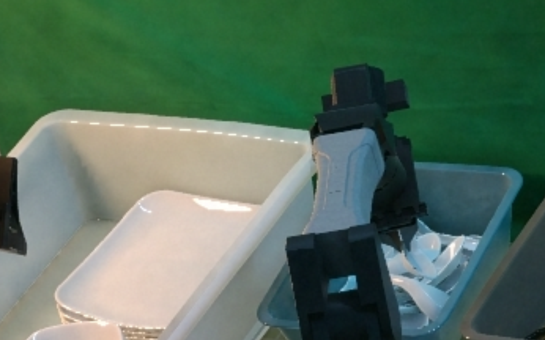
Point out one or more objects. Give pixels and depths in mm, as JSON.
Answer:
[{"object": "white spoon", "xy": [418, 263], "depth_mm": 3996}]

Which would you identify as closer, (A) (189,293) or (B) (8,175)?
(B) (8,175)

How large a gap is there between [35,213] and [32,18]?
232mm

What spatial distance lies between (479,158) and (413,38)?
0.171m

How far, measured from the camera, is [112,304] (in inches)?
166.31

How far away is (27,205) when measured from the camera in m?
4.360

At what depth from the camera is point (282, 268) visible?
13.498 feet

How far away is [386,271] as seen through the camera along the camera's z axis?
3.606m

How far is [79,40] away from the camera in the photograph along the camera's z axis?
435.5 centimetres

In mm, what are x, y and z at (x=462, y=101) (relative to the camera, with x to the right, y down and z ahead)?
(215, -78, 4159)

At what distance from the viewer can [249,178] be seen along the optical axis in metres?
4.288

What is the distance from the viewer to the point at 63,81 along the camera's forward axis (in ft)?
14.461

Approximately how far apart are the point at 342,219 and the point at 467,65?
56.0 centimetres

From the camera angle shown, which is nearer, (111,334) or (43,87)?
(111,334)

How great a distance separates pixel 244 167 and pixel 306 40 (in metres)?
0.182

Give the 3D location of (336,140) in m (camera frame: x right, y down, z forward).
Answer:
(0.065, -0.030, 3.735)

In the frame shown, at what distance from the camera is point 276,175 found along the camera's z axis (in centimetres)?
426.4
